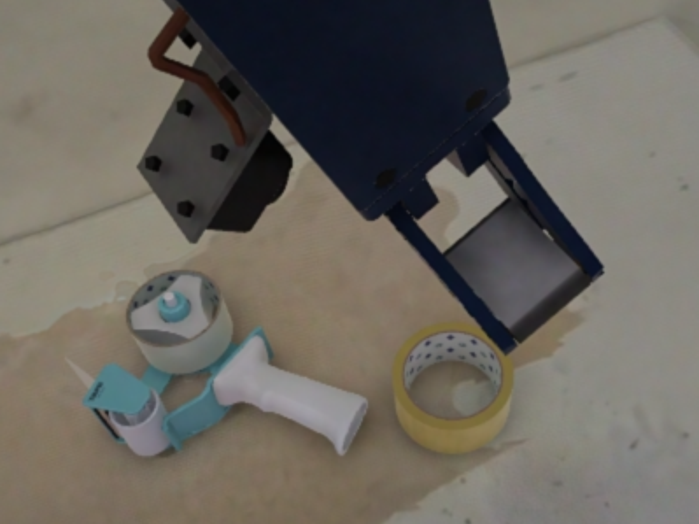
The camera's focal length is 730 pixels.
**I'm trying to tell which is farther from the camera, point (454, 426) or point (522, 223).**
Point (454, 426).

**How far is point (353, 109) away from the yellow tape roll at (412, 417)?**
Approximately 454 millimetres.

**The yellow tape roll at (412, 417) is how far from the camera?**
Approximately 551 millimetres.

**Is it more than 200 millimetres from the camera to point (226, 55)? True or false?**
False.

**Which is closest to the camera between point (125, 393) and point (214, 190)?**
Point (214, 190).

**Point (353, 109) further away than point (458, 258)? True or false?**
False.

